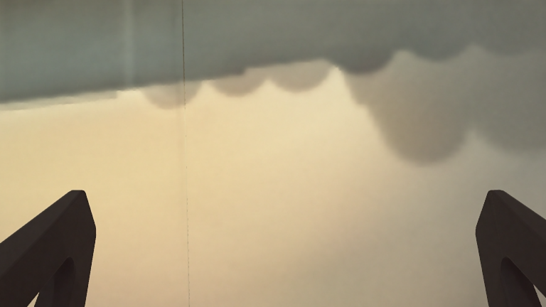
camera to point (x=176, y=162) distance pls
In this image, the depth of point (x=176, y=162) is roughly 89.5 centimeters.
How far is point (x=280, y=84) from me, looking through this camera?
Judging by eye, point (x=280, y=84) is 87.4 centimeters from the camera.
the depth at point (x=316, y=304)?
The range from the camera to point (x=316, y=304) is 81.3 centimeters.
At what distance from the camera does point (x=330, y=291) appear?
Point (x=330, y=291) has a depth from the camera of 81.2 centimeters.
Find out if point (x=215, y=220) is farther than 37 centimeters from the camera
yep
